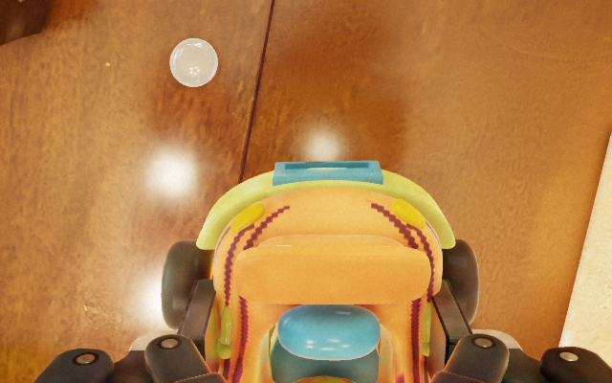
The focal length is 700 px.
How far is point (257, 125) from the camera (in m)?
0.295
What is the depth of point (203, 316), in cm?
18.4
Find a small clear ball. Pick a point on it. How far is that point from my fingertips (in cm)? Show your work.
Where the fingertips would meet: pixel (321, 302), depth ≈ 21.7 cm
Small clear ball: pixel (192, 53), depth ≈ 27.8 cm
Ahead = object depth - fingertip depth = 27.8 - 21.7 = 6.1 cm
Right of the fingertips ≈ -5.0 cm
Down from the fingertips ≈ -8.9 cm
Distance = sqrt(ahead^2 + right^2 + down^2) = sqrt(6.1^2 + (-5.0)^2 + (-8.9)^2) = 11.9 cm
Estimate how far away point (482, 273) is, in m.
0.318
